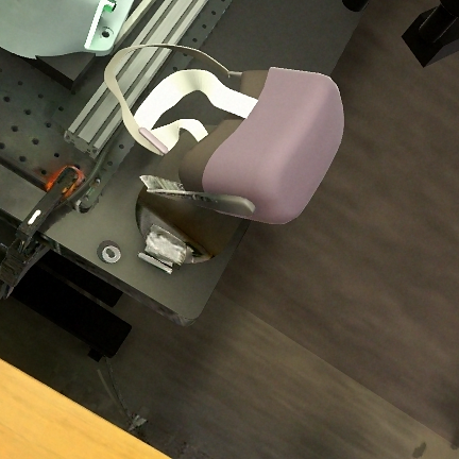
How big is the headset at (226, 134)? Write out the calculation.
Actual size ≈ 21.6 cm
Edges: (122, 114), (334, 156)
Apparent size = √((334 − 122)² + (156 − 114)²) = 216 px
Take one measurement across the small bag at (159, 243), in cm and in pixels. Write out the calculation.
Actual size ≈ 5.0 cm
Edges: (145, 233), (184, 260)
Apparent size = √((184 − 145)² + (260 − 233)²) = 47 px
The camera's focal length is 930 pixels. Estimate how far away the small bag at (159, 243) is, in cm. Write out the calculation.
Depth = focal length × actual size ÷ apparent size = 930 × 5.0 ÷ 47 = 98.9 cm
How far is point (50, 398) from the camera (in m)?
0.874
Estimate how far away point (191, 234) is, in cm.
101.4
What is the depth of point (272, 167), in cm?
84.2
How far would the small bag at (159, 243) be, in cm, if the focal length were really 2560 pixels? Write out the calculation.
Depth = focal length × actual size ÷ apparent size = 2560 × 5.0 ÷ 47 = 272.3 cm
